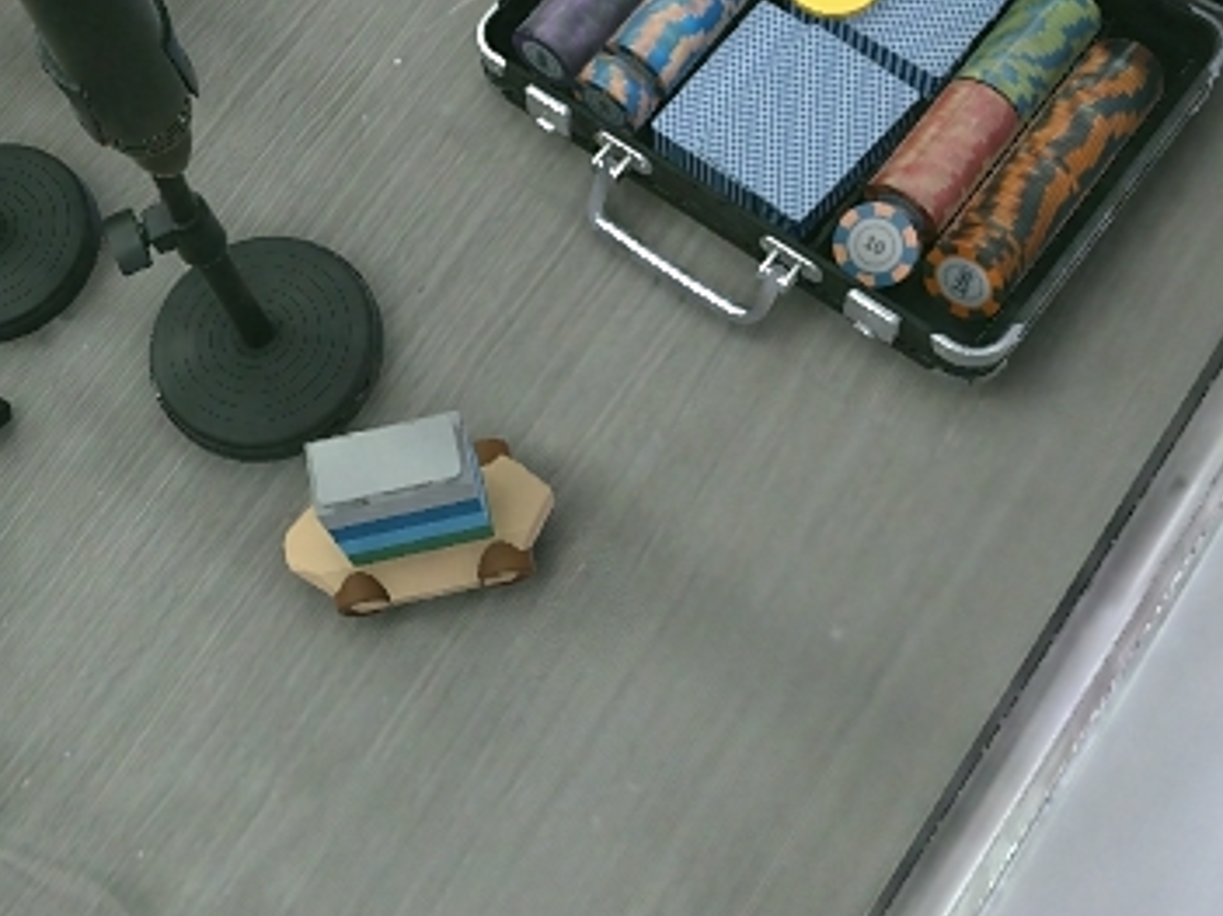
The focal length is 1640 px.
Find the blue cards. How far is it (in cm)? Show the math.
Position in the image: (806, 95)
Edge pixels: (746, 184), (870, 59)
Apparent size = sqrt((870 - 746)^2 + (184 - 59)^2) = 176 px
Actual size: about 8.8 cm
Depth = focal length * actual size / apparent size = 1640 * 8.8 / 176 = 82.0 cm
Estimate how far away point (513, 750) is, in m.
0.708
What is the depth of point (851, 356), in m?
0.755
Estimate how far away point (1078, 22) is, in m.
0.763
